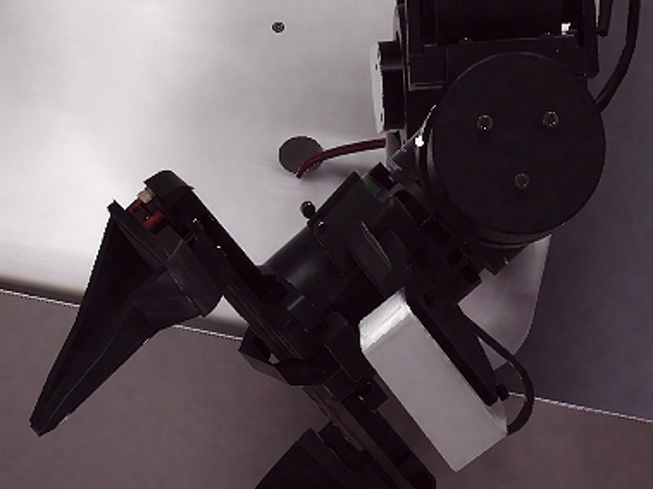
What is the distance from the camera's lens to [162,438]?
1.619 m

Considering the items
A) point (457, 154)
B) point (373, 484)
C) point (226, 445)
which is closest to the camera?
point (457, 154)

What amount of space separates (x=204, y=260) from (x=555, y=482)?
28.3cm

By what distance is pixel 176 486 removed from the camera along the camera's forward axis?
5.273ft

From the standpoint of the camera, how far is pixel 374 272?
54.59 inches

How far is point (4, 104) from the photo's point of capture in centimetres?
170.1

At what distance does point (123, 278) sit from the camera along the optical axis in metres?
1.421

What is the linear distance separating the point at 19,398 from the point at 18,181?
0.104 metres

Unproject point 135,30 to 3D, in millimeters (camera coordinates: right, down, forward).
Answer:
(-82, -92, 1722)

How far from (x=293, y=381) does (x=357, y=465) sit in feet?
0.161

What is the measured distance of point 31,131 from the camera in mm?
1694

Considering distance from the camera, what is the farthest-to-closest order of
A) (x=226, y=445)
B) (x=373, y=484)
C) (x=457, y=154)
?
(x=226, y=445), (x=373, y=484), (x=457, y=154)

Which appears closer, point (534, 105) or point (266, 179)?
point (534, 105)

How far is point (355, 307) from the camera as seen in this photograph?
1.405m

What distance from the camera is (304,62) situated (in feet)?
5.620

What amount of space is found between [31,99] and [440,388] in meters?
0.393

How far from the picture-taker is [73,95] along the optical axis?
1704 millimetres

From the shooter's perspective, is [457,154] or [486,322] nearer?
[457,154]

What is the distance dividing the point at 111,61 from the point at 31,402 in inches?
6.65

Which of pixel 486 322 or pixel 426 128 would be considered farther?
pixel 486 322

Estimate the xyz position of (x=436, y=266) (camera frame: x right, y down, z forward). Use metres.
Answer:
(0.039, 0.008, 1.411)

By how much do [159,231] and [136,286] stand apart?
0.037 m

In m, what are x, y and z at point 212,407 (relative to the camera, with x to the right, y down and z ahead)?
(-0.046, 0.066, 1.627)
